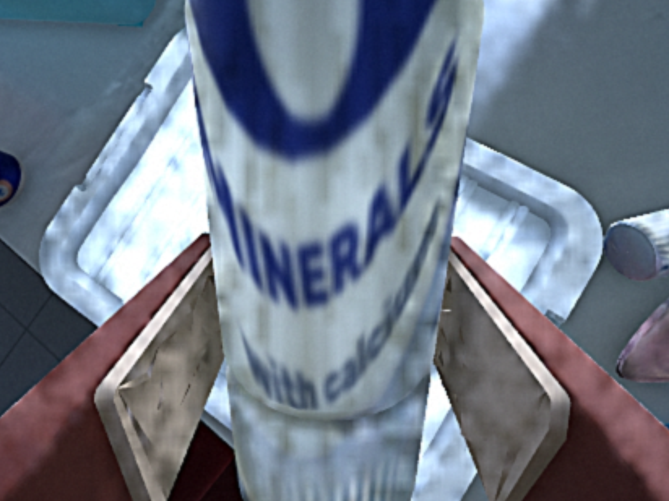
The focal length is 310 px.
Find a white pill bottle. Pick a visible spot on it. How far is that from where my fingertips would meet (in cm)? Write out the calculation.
Where the fingertips would meet: at (329, 284), depth ≈ 7.0 cm
White pill bottle: at (310, 38), depth ≈ 3.0 cm
Forward = object depth - fingertip depth = 3.0 - 7.0 = -4.0 cm
Right of the fingertips ≈ -0.2 cm
Down from the fingertips ≈ -2.8 cm
Distance = √(forward² + right² + down²) = √((-4.0)² + (-0.2)² + (-2.8)²) = 4.9 cm
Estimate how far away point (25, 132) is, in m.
0.25
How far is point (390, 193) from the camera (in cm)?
3.6
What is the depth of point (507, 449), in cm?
3.7
